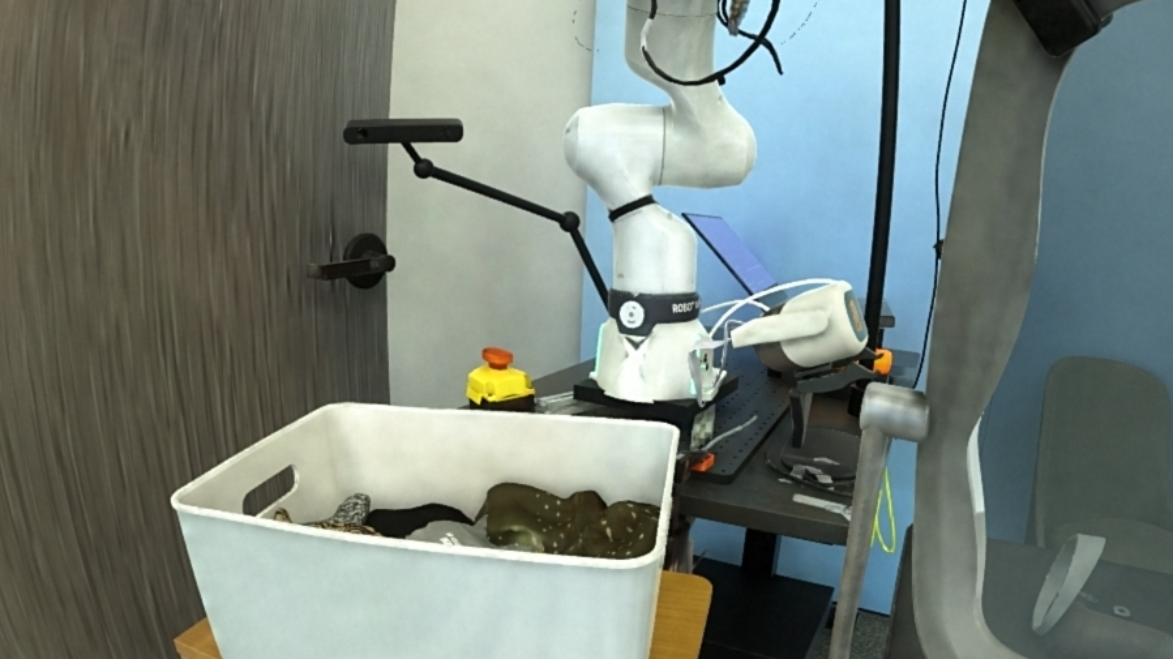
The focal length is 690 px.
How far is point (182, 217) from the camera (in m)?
0.773
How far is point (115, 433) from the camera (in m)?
0.745
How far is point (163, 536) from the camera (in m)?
0.824
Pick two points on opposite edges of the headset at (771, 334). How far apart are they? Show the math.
True size ≈ 7.4 cm
Edges: (764, 312), (784, 371)
Apparent size = √((784 - 764)² + (371 - 312)²) = 62 px
